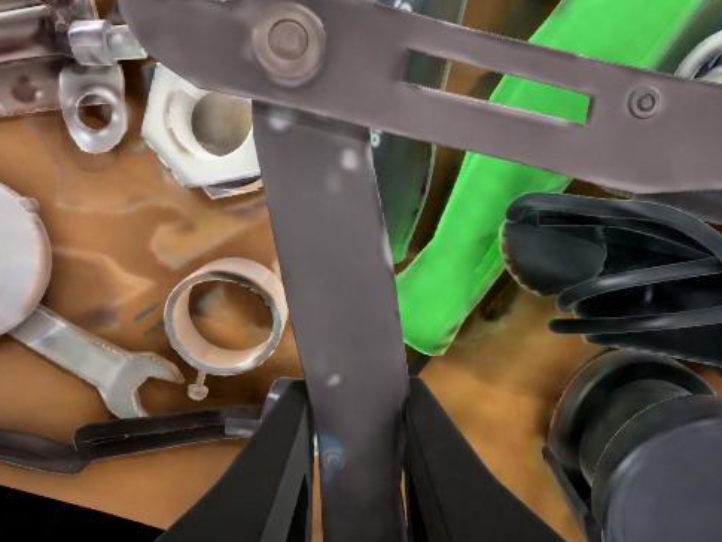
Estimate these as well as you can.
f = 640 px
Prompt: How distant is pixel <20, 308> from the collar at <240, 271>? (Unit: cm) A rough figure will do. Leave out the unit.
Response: 6

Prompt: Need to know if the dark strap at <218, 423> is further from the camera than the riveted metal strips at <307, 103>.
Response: yes

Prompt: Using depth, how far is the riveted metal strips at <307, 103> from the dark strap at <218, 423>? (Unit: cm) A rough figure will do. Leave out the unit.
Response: 12

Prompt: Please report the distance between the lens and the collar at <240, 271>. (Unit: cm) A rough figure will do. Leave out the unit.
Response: 16

